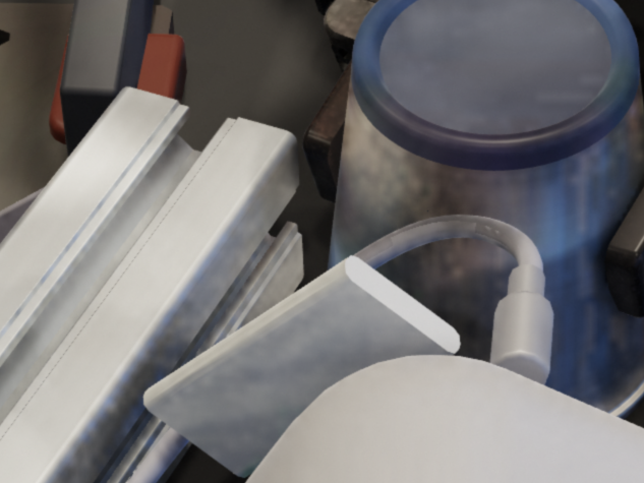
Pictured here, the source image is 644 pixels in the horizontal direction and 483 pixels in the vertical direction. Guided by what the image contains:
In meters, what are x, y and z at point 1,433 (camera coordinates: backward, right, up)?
(-0.526, -0.056, -0.034)

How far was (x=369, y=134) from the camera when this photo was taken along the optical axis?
1.818ft

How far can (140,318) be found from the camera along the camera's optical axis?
545mm

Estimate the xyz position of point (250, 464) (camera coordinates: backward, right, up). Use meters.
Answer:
(-0.510, -0.012, -0.038)

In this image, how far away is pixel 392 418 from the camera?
1.441 feet

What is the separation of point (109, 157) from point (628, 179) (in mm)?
100

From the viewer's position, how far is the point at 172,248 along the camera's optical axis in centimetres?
55.9

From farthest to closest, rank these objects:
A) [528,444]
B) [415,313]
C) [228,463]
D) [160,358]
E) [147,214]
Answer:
[147,214] → [160,358] → [228,463] → [415,313] → [528,444]

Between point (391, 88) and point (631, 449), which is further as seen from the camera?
point (391, 88)

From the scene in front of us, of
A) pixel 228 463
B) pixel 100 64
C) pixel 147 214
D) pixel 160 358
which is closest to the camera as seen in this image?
pixel 228 463

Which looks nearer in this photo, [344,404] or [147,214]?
[344,404]

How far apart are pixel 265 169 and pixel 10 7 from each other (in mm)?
120

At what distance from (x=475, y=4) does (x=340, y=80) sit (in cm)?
3.4

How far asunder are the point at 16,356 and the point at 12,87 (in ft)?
0.37

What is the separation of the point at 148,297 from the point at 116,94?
8.1 cm

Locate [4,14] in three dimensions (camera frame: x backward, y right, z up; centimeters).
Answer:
(-67.1, -7.1, 5.1)

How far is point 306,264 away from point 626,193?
3.35 inches

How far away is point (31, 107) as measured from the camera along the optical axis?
25.46 inches

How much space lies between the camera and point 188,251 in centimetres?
55.8

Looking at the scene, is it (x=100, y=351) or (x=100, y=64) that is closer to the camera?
(x=100, y=351)

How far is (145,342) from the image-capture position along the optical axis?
54.2 centimetres

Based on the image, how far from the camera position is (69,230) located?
563mm

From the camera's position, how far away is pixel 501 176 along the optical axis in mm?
543
